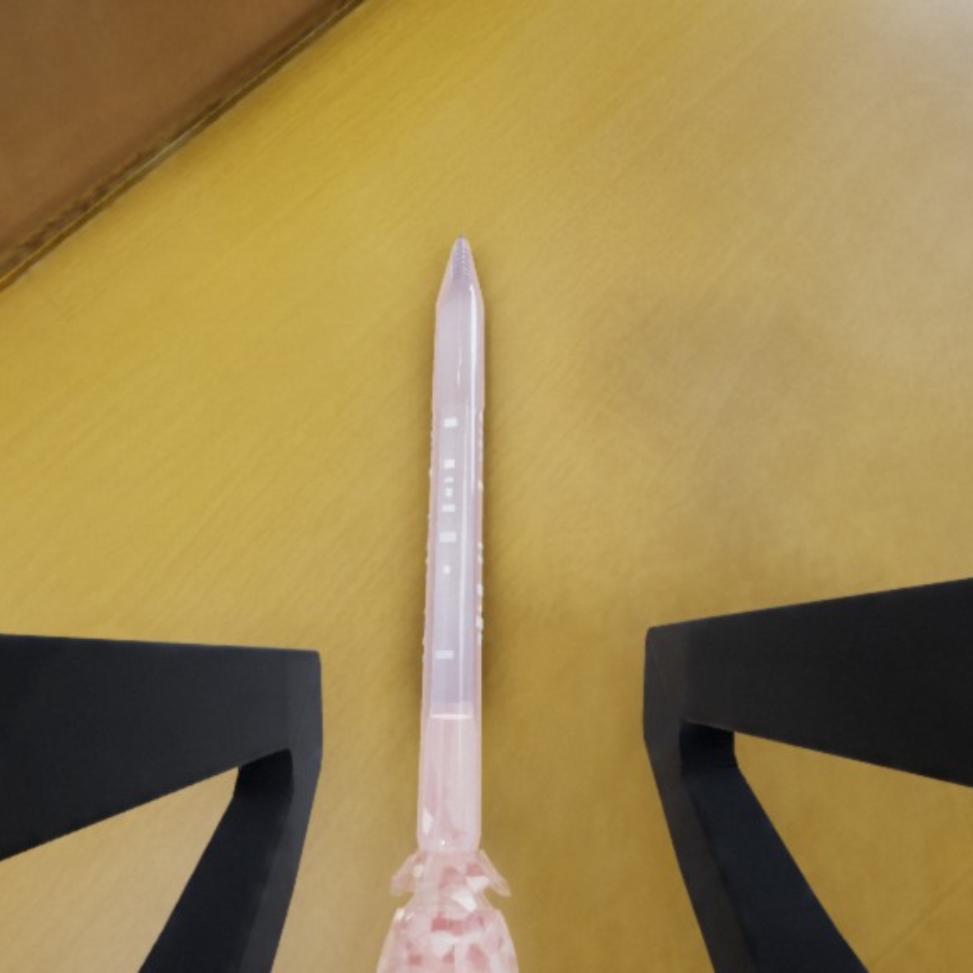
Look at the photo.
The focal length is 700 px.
In the plane normal to the approach direction, the tool must move to align with the pink pen by 0.7cm to the left and 4.1cm down.
For the arm to point straight at the spot at pixel (762, 455), its up/down shift in the gripper's own frame is 2.4cm up.
Compared with the jaws, the spot at pixel (762, 455) is off to the right.
I need to move sideways to line up with the spot at pixel (296, 413), and the move is 4.0cm to the left.
The TCP, moving up or down in the tool frame to center on the spot at pixel (296, 413), needs to go 3.3cm up.
